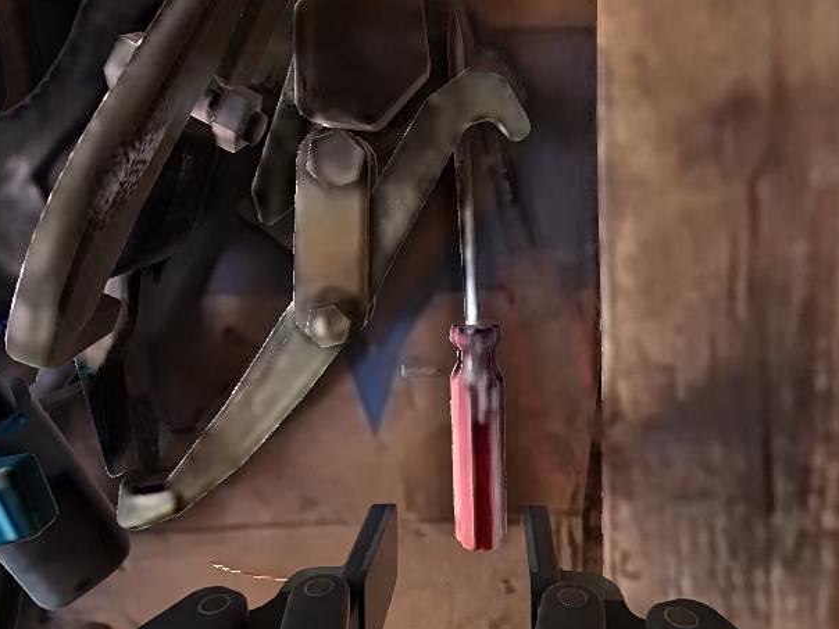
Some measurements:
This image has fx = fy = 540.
To face the point at (x=345, y=96) head-on, the hand should translate three centimetres left and thirteen centimetres up.
To face the point at (x=338, y=546) head-on, the hand should translate five centimetres left and four centimetres down.
From the end effector fingertips to the red screwdriver at (x=479, y=479) it is four centimetres.
The along-axis distance from the fingertips to the point at (x=345, y=96) works out to one centimetre.
The point at (x=338, y=546) has a depth from the camera of twenty-one centimetres.
